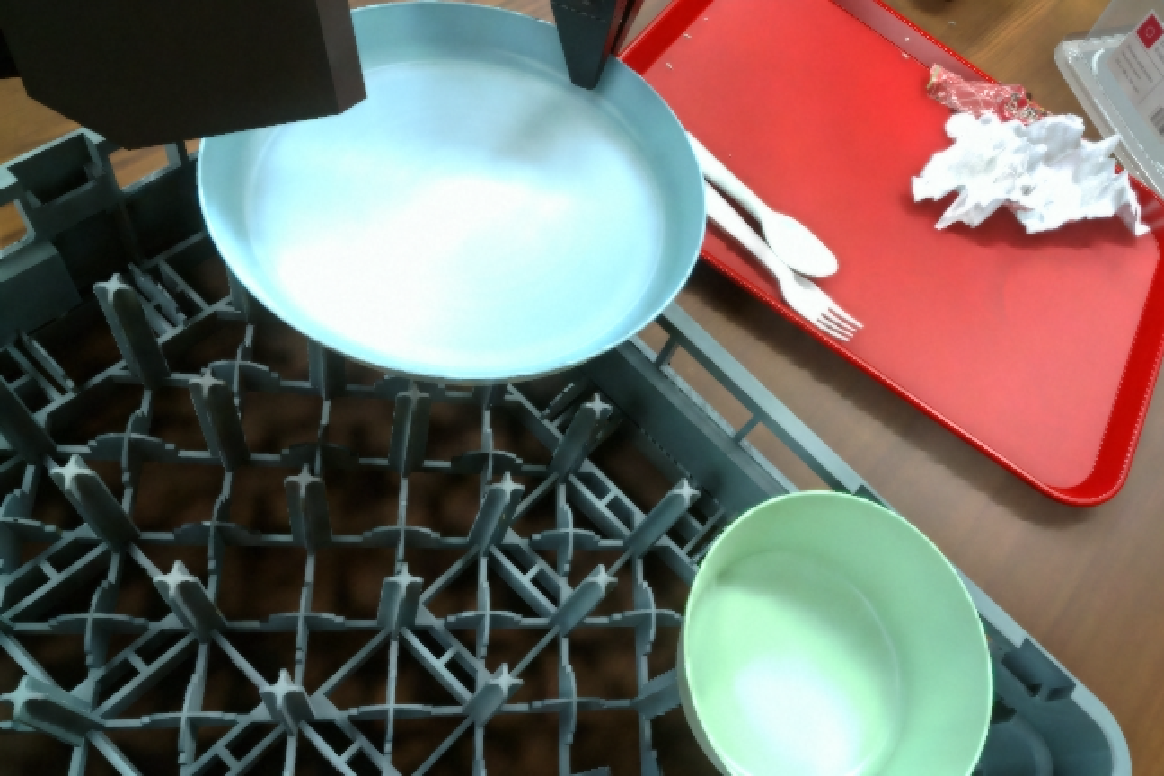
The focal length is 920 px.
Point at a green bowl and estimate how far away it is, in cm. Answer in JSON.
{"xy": [818, 679], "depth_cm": 36.3}
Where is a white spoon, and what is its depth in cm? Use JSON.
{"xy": [775, 229], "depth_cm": 57.2}
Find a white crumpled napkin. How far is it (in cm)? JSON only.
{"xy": [1085, 194], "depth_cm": 65.5}
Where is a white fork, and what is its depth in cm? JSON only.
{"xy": [812, 304], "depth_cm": 56.1}
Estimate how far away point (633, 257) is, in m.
0.368
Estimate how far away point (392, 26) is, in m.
0.384
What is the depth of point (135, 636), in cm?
38.1
